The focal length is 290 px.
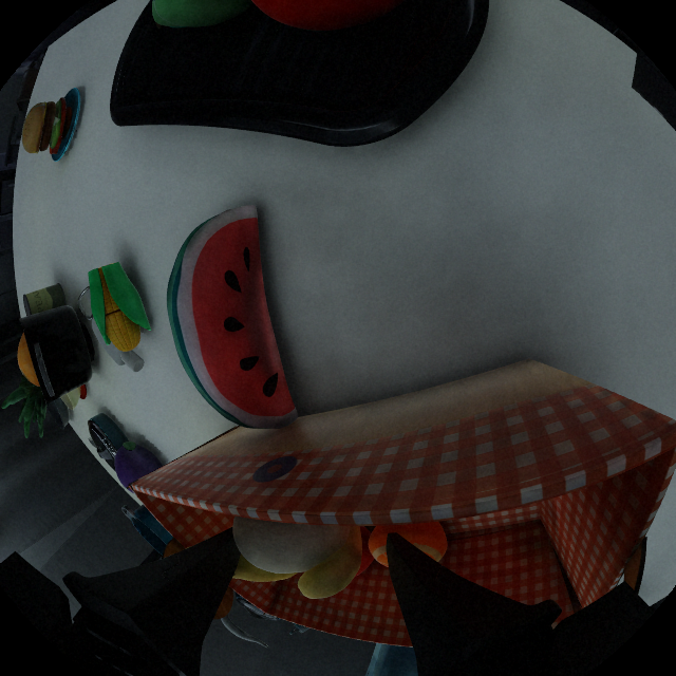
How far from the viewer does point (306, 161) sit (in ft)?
0.42

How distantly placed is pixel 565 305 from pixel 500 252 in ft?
0.15

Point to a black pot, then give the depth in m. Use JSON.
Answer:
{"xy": [61, 334], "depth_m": 0.224}

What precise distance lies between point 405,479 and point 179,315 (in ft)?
0.40

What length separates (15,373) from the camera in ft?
2.90

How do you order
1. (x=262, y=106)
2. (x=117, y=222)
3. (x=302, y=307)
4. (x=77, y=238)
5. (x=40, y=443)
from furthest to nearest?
(x=40, y=443) → (x=77, y=238) → (x=117, y=222) → (x=302, y=307) → (x=262, y=106)

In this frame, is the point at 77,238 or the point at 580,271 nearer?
the point at 580,271

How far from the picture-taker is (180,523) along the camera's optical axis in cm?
15.5

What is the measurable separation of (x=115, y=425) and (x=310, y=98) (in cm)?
45.6

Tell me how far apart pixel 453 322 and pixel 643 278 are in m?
0.12

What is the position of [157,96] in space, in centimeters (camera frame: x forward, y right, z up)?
(13.4, -13.8, 18.5)

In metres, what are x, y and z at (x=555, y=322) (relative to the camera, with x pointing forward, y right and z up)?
(0.117, 0.110, 0.008)

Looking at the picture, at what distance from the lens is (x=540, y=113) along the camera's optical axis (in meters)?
0.08

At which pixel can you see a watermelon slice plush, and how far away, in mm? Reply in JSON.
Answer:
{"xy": [244, 368], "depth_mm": 149}

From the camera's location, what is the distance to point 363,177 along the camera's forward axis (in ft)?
0.41

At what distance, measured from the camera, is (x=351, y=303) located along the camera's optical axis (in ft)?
0.49

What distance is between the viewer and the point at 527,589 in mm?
108

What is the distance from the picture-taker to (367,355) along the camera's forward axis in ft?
0.52

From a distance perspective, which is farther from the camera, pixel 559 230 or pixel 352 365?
pixel 352 365
